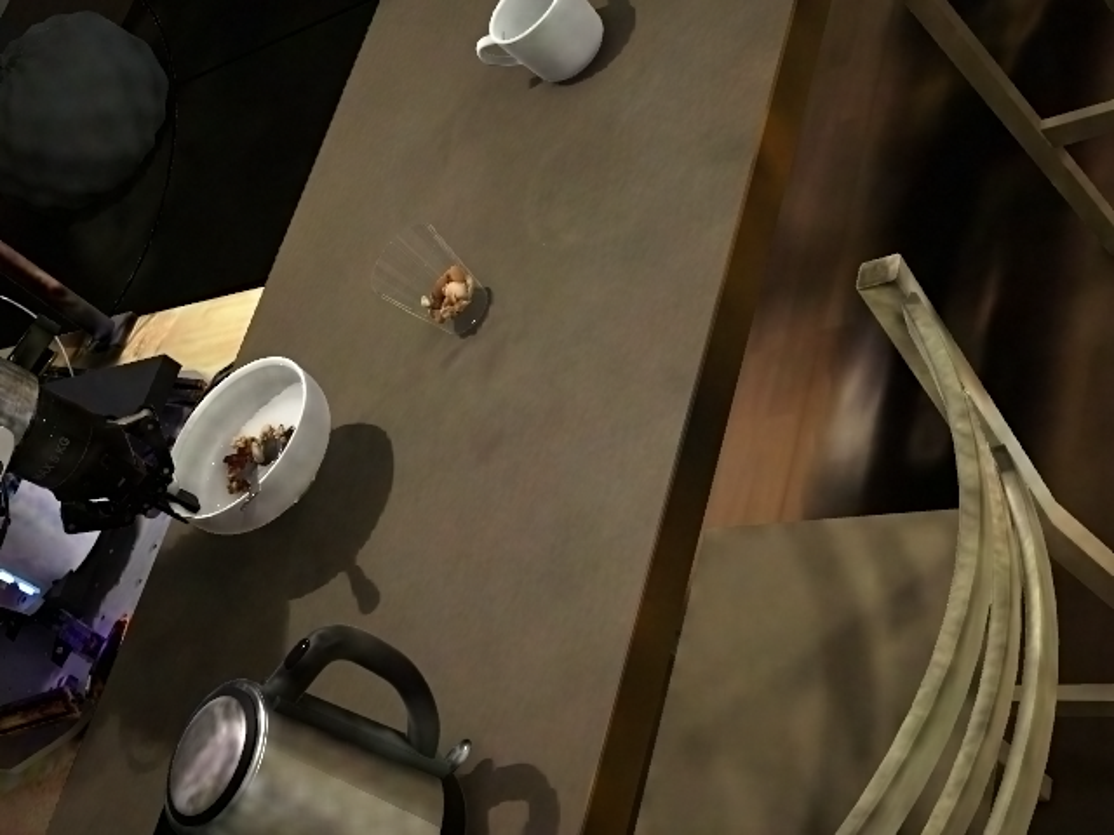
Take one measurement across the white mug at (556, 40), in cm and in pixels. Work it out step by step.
Physical size ≈ 11.7 cm
Edge pixels: (479, 40), (601, 40)
Size in the image = 601 − 479 = 122 px
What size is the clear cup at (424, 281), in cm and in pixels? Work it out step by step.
Physical size ≈ 10.3 cm
Edge pixels: (387, 243), (470, 327)
Size in the image = √((470 − 387)² + (327 − 243)²) = 118 px
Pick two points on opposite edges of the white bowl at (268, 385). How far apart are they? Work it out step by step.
Physical size ≈ 15.9 cm
Edge pixels: (182, 518), (316, 384)
Size in the image = √((316 − 182)² + (518 − 384)²) = 190 px
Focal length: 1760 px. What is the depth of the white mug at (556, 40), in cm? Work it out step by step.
Depth = focal length × physical size / size in the image = 1760 × 11.7 / 122 = 168.8 cm
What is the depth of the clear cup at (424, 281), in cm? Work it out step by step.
Depth = focal length × physical size / size in the image = 1760 × 10.3 / 118 = 153.6 cm
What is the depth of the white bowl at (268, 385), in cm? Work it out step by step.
Depth = focal length × physical size / size in the image = 1760 × 15.9 / 190 = 147.3 cm
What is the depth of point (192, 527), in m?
1.670
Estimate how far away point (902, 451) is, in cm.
238.8
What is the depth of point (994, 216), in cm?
250.3
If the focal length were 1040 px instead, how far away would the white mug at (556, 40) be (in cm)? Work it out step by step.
Depth = focal length × physical size / size in the image = 1040 × 11.7 / 122 = 99.7 cm
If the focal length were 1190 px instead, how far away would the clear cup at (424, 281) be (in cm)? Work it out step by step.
Depth = focal length × physical size / size in the image = 1190 × 10.3 / 118 = 103.9 cm
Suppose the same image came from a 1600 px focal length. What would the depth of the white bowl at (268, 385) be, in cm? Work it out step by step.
Depth = focal length × physical size / size in the image = 1600 × 15.9 / 190 = 133.9 cm
